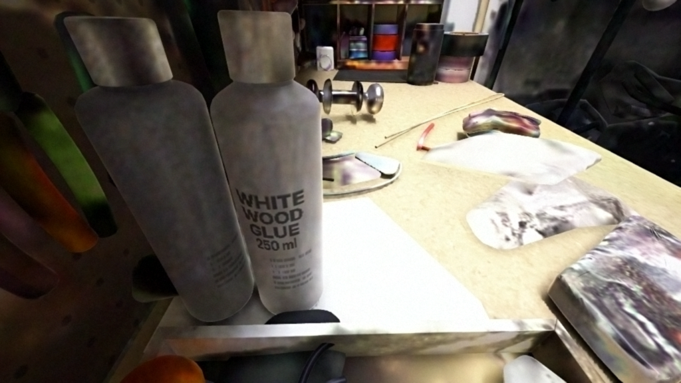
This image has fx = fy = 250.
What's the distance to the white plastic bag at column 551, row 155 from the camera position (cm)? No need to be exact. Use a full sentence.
The depth of the white plastic bag at column 551, row 155 is 30 cm.

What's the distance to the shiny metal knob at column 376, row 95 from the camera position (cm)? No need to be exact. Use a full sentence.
The depth of the shiny metal knob at column 376, row 95 is 48 cm.

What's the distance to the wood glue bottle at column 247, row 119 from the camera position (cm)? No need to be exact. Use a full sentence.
The depth of the wood glue bottle at column 247, row 119 is 10 cm.

